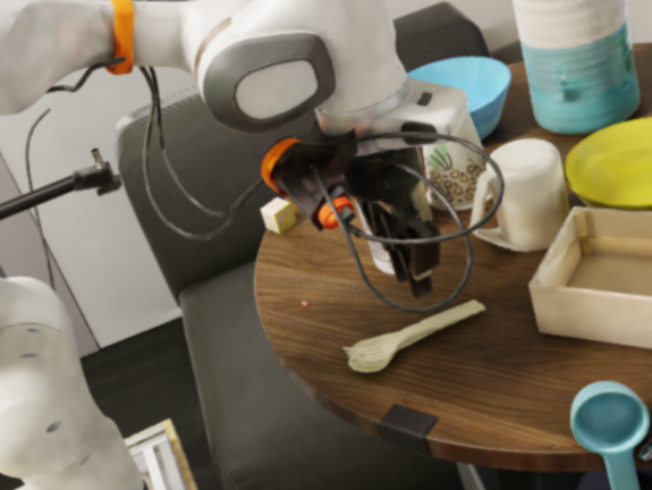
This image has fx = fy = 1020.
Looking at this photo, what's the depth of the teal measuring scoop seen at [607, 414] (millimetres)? 908 mm
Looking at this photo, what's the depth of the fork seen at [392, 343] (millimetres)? 1058 mm
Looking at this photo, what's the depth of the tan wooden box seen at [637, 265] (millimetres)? 1069 mm
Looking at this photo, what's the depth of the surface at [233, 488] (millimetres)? 2030 mm
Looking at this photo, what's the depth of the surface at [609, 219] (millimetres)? 1069 mm
